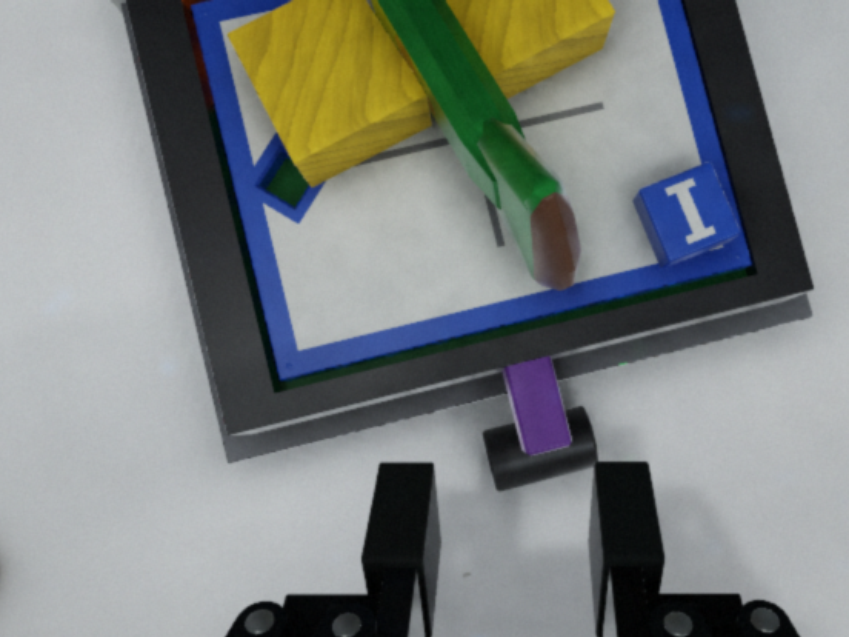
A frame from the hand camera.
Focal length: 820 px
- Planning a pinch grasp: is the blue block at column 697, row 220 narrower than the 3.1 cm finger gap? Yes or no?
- Yes.
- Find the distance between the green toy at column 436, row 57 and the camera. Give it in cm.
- Approximately 14.5 cm.
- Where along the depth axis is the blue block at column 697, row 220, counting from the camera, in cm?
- Approximately 16.2 cm.
